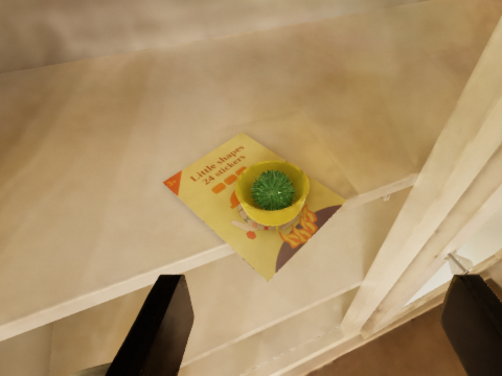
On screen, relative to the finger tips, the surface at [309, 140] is higher.
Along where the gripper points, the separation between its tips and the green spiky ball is 132 mm.
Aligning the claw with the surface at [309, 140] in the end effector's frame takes 16 mm to the right and 33 mm down.
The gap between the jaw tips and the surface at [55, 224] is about 262 mm.
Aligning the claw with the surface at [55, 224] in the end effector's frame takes 214 mm to the left and 74 mm down.
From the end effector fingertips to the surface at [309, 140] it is 239 mm.
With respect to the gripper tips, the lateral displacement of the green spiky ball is 28 mm to the left.
